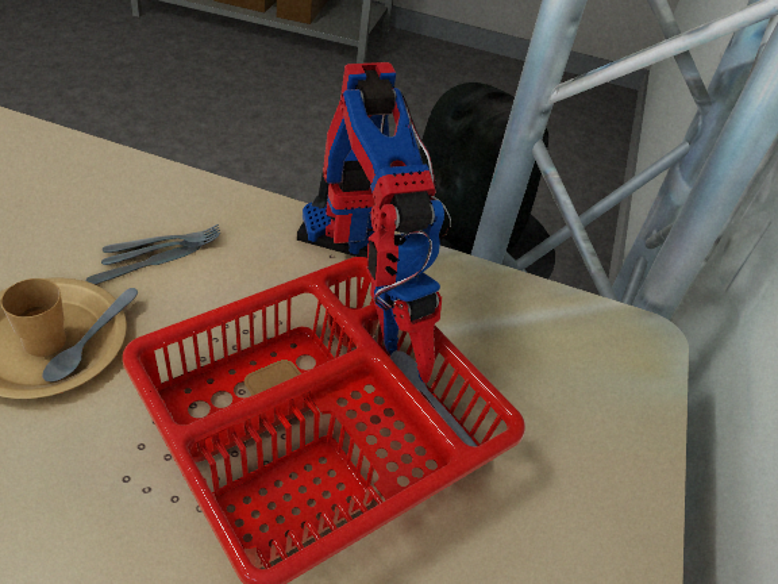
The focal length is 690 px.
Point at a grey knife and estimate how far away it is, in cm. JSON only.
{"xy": [174, 253], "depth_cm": 84.8}
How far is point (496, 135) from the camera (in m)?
1.05
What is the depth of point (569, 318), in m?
0.84
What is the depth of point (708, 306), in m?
1.06
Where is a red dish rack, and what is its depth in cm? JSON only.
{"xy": [188, 442], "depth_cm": 58.9}
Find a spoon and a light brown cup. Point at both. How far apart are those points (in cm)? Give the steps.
Spoon: at (64, 360), depth ≈ 71.0 cm
Light brown cup: at (38, 311), depth ≈ 72.3 cm
Difference in the image plane ≈ 5.9 cm
Depth difference = 72.3 − 71.0 = 1.3 cm
Distance = √(difference in the image plane² + depth difference²) = √(5.9² + 1.3²) = 6.0 cm
